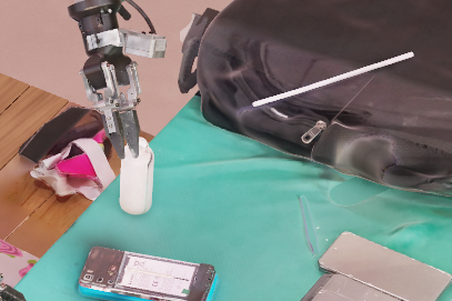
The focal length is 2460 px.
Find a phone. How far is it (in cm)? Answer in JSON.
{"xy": [379, 261], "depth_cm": 320.0}
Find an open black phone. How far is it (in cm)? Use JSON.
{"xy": [100, 271], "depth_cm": 317.4}
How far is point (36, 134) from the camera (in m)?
3.894
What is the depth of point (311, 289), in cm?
317.5
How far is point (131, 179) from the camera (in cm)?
324.3
